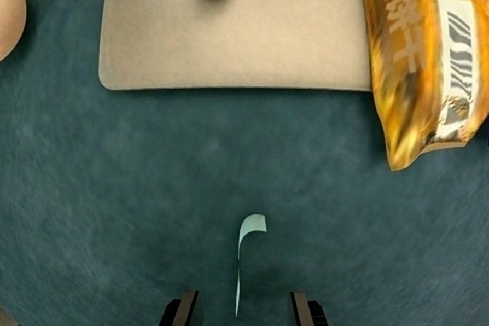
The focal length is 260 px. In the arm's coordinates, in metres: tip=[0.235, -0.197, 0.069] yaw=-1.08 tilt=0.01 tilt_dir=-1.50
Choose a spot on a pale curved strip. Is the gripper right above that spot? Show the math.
Pale curved strip: at (260, 223)
Going straight down, the gripper lands at: (245, 262)
Offset right in the image ~ 0.008 m
Offset up in the image ~ 0.033 m
Image right, in the arm's axes = (cos(yaw), sin(yaw)) = (cos(-1.08), sin(-1.08)) = (0.471, -0.882)
Image up, in the arm's axes = (-sin(yaw), cos(yaw)) = (0.882, 0.471)
Move = offset right * image right + offset up * image up = 0.008 * (0.471, -0.882) + 0.033 * (0.882, 0.471) = (0.033, 0.008) m
Goal = tip + move = (0.235, -0.197) + (0.033, 0.008) = (0.268, -0.189) m
Distance to move = sqrt(0.033**2 + 0.008**2) = 0.034 m
Lined up (within 0.02 m)? 0.034 >= 0.02, so no
